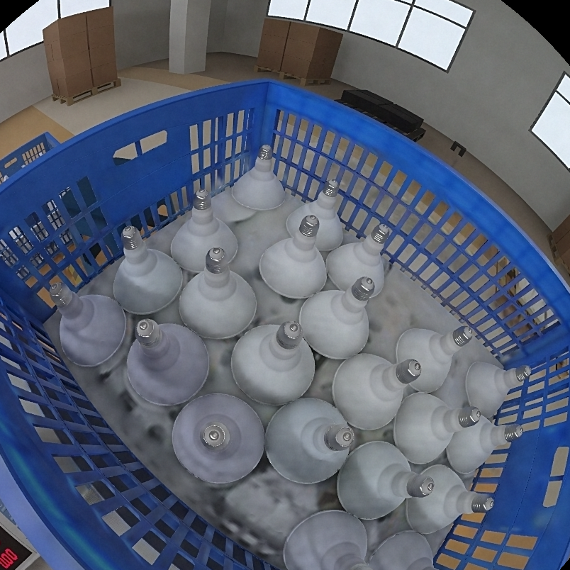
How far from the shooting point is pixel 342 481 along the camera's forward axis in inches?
10.85

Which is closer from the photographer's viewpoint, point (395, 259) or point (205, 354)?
point (205, 354)

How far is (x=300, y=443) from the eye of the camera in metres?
0.262

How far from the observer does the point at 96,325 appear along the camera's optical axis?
11.46 inches

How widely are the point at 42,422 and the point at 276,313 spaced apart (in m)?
0.339

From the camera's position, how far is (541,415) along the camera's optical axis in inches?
10.50

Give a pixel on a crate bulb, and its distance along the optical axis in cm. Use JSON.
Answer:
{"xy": [373, 392], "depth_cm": 31.2}

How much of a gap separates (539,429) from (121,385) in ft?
2.166

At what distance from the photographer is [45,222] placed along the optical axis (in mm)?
249

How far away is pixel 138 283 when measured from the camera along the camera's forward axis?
339 mm

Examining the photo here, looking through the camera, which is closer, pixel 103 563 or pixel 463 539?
pixel 103 563

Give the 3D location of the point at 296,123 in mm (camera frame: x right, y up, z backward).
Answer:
(27, 324, -470)

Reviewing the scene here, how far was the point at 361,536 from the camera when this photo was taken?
21.5cm

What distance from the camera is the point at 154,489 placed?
29.1cm

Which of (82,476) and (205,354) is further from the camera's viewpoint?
(205,354)

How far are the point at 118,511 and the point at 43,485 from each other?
136 mm

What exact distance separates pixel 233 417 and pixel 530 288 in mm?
537

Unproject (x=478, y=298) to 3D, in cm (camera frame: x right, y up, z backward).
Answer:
(39.0, -1.6, -44.3)
